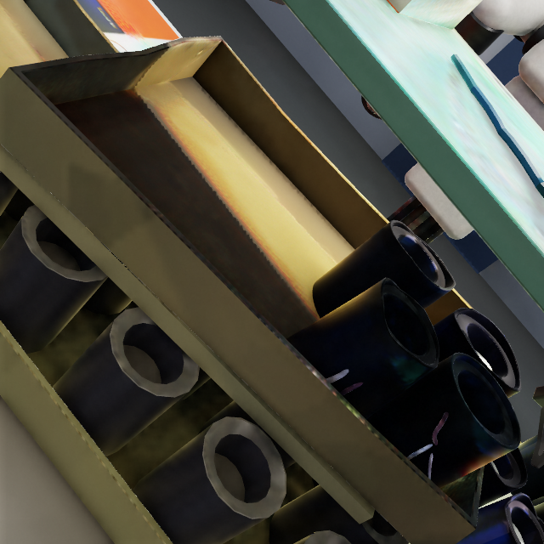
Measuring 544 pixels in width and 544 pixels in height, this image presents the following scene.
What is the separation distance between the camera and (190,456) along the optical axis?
476mm

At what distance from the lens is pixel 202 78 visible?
2.575 ft

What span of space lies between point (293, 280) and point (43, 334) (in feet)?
0.857

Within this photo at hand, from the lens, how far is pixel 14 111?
1.535 ft

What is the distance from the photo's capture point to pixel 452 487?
579 millimetres

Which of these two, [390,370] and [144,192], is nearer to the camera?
[390,370]

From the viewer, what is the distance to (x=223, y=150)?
728 millimetres

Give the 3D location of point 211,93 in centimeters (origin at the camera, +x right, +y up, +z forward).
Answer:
(-7.9, 23.2, 79.0)

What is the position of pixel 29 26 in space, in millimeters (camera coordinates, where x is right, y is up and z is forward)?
(-351, 355, 876)

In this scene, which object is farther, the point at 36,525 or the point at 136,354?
the point at 136,354

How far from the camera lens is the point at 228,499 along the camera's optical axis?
0.453m

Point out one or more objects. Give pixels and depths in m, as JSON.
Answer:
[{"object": "brown box", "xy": [161, 126], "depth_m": 0.662}]

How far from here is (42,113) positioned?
461mm

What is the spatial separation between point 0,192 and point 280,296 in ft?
0.913

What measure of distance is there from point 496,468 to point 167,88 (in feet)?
2.140

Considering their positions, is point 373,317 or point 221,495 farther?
point 373,317

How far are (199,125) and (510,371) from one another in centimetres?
44.3

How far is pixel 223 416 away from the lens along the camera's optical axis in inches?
23.68
